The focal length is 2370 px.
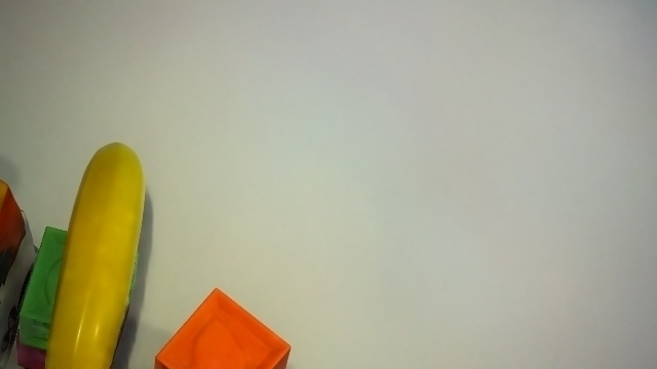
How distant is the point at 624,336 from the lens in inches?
56.78

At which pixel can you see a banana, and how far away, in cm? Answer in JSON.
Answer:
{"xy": [112, 262], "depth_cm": 127.6}

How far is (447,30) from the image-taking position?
150.3 cm

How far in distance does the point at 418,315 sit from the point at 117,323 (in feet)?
0.753

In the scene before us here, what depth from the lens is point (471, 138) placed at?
147.9 centimetres

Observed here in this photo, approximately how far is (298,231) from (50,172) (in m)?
0.155

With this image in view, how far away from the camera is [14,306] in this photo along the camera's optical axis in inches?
54.09

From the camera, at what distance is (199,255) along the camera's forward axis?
4.704ft

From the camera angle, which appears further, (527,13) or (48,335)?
(527,13)

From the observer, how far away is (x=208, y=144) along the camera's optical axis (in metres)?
1.460

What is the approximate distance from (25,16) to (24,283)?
0.186 meters

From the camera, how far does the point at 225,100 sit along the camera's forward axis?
1471 mm

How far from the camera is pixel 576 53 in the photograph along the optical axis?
150.6 centimetres

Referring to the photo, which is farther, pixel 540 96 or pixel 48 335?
pixel 540 96

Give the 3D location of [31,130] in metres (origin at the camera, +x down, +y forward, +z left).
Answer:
(-0.033, 1.452, 0.182)

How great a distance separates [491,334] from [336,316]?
0.095 metres

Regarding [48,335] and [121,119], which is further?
[121,119]

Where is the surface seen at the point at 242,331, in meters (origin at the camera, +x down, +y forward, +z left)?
(0.081, 1.311, 0.047)
